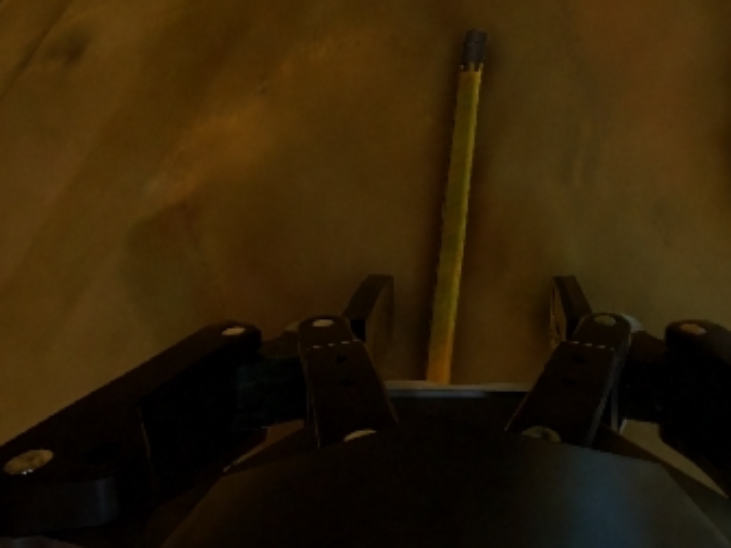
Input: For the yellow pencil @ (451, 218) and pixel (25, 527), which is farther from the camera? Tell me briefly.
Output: Of the two, the yellow pencil @ (451, 218) and pixel (25, 527), the farther is the yellow pencil @ (451, 218).
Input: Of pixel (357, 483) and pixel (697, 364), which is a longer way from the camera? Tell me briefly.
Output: Of pixel (357, 483) and pixel (697, 364), the one with the larger depth is pixel (697, 364).
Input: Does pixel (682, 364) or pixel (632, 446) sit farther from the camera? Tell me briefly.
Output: Of the two, pixel (682, 364) and pixel (632, 446), the farther is pixel (682, 364).
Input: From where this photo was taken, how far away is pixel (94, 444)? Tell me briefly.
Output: The range from the camera to pixel (94, 444) is 0.105 m.
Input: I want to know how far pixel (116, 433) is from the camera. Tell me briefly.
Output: Pixel (116, 433) sits 0.107 m from the camera.
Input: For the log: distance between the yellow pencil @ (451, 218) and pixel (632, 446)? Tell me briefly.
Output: The segment joining the yellow pencil @ (451, 218) and pixel (632, 446) has a length of 0.107 m.
